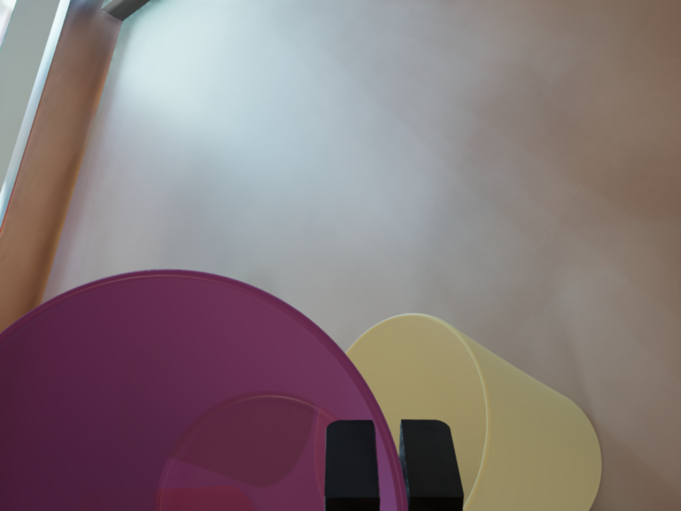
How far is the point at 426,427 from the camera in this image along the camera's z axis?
0.389ft

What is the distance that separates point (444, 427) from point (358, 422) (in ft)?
0.045

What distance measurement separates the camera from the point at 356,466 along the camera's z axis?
0.360 feet

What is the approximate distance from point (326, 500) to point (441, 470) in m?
0.018

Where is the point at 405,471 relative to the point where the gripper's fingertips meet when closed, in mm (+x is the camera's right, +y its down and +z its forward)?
(2, -2, -14)

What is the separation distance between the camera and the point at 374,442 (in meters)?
0.115

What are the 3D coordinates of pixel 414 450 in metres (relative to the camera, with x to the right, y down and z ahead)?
(0.011, 0.030, 0.113)

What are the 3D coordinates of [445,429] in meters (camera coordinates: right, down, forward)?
(0.017, 0.028, 0.118)

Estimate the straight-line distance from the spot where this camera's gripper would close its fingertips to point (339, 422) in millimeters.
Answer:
12

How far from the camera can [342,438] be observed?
116 mm

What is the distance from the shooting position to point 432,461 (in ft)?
0.364

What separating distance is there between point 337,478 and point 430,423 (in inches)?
0.78

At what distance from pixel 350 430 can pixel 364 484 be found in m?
0.013

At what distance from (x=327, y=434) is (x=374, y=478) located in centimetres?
1.2

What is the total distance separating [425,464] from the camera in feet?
0.362

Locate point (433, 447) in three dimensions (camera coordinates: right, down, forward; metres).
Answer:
(0.014, 0.029, 0.114)

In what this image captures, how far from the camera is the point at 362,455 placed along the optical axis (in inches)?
4.41

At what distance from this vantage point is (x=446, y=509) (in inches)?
4.13

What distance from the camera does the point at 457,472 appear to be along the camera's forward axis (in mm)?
109
